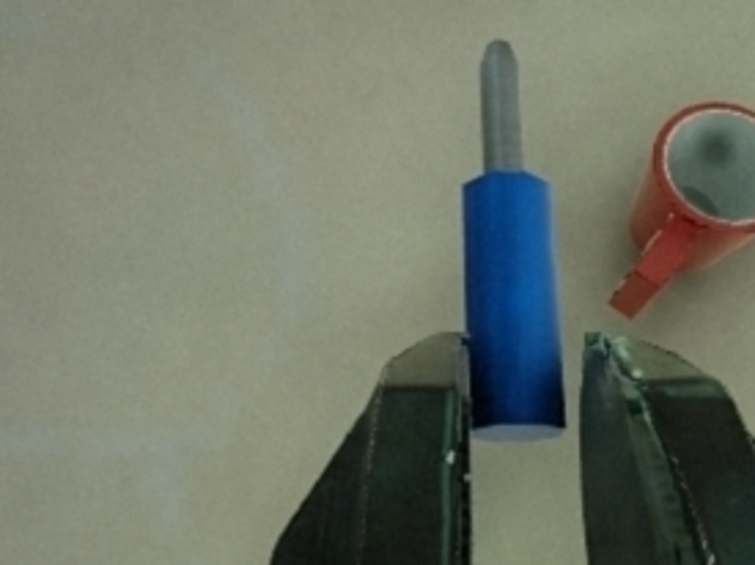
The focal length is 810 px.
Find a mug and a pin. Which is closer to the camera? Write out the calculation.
Mug: pixel (684, 190), depth ~ 17.6 cm
Pin: pixel (506, 267), depth ~ 10.2 cm
Depths: 10.2 < 17.6
Answer: pin
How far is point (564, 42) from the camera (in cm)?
19.3
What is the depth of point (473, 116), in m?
0.185
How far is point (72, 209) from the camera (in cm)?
17.2
